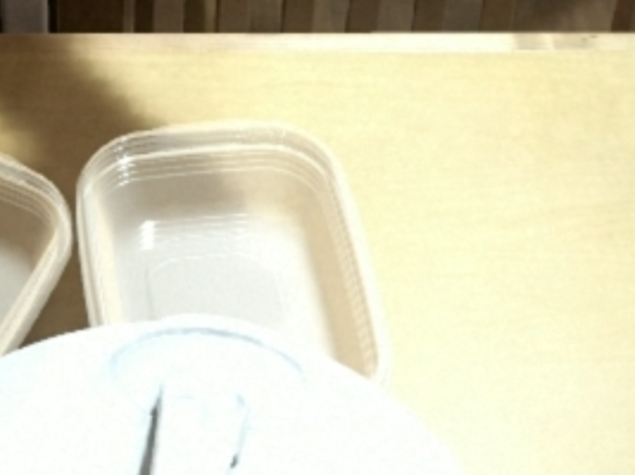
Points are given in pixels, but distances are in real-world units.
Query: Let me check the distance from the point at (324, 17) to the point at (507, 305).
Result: Approx. 50.8 inches
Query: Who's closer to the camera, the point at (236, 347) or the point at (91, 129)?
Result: The point at (236, 347)
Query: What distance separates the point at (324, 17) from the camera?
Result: Approx. 93.8 inches
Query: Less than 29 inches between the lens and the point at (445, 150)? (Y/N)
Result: N
